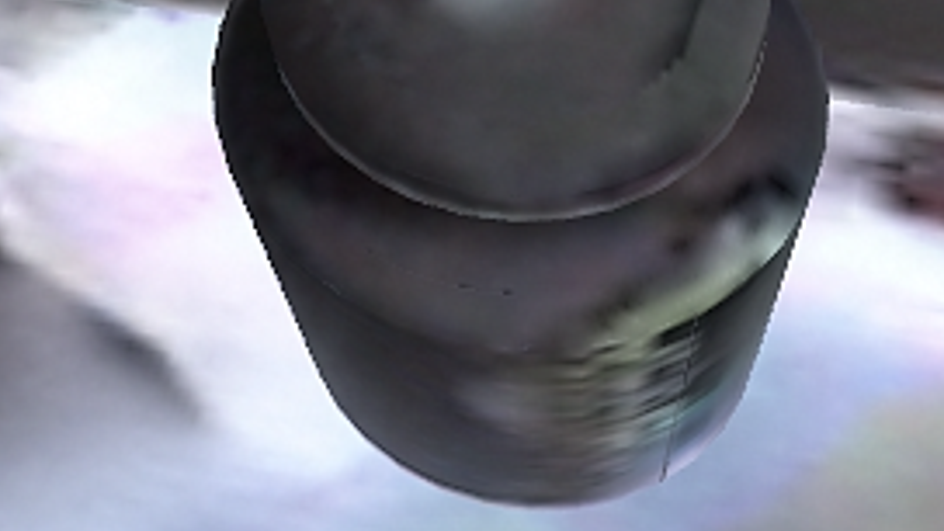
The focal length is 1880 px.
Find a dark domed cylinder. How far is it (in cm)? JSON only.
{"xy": [640, 109], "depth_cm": 13.6}
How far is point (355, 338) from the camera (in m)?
0.163
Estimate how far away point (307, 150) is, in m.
0.153
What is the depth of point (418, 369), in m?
0.162
